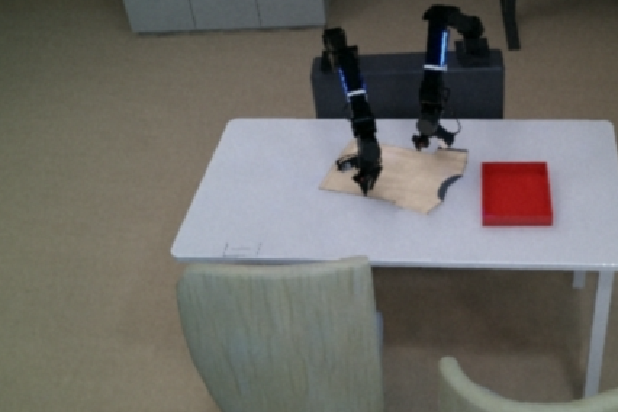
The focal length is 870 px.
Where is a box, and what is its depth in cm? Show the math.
Pixel: (501, 183)
Edge pixels: (481, 194), (551, 194)
Span in the image = 551 - 481 = 70 px
Real span ≈ 22.2 cm
Depth = focal length * real span / span in the image = 870 * 22.2 / 70 = 275.9 cm
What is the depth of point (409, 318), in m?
3.443
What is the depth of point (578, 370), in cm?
320.0
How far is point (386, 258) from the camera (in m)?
2.592
